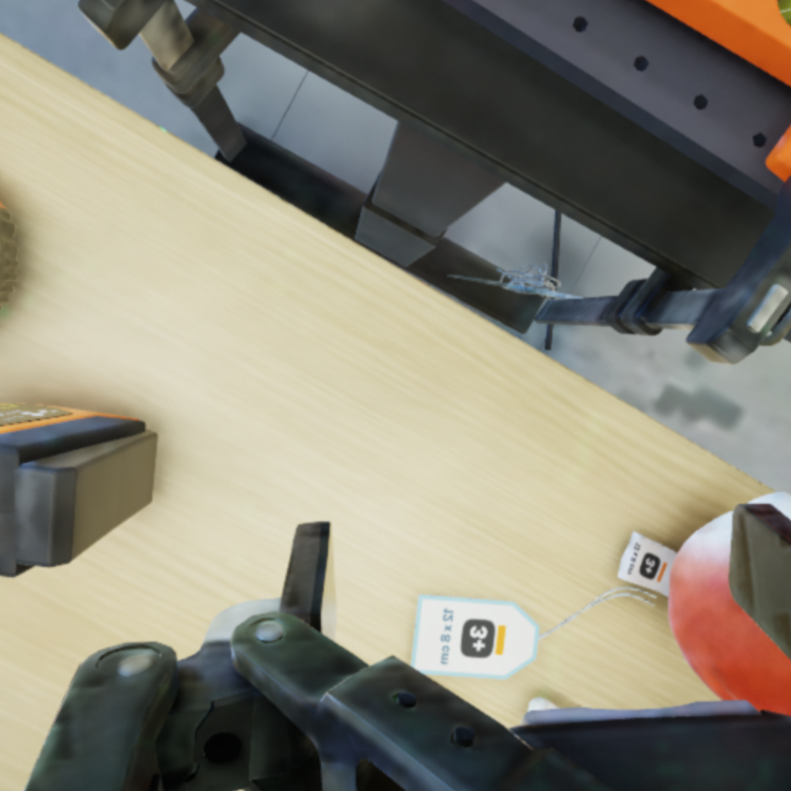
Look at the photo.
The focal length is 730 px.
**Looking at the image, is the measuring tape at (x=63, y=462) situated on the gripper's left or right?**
Left

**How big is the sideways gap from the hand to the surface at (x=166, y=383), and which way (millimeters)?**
Left 114 mm

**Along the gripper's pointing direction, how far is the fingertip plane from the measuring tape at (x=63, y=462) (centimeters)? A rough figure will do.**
Around 5 cm

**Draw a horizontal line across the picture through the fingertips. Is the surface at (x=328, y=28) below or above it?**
Above

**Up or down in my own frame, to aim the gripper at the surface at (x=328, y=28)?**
Up

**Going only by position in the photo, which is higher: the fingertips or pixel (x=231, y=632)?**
The fingertips

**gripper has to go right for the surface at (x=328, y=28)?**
No

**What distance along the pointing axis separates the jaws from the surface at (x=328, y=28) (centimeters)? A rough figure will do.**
Around 13 cm

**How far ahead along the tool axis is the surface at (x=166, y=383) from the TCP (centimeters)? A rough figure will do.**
Around 13 cm

